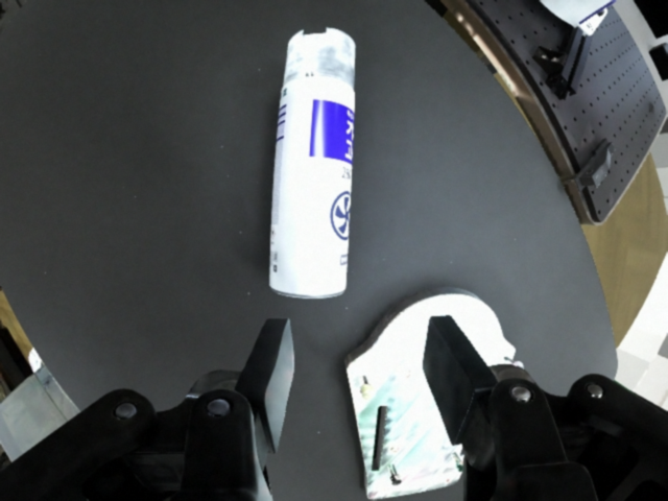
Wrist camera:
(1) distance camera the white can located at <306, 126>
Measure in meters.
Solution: 0.189
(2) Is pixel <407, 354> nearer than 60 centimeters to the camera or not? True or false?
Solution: true
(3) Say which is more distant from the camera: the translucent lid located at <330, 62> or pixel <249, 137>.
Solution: pixel <249, 137>
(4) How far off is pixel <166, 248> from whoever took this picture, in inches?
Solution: 9.7
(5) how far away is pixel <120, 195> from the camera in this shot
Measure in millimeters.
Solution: 237
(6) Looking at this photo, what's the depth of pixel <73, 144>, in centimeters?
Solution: 22.4
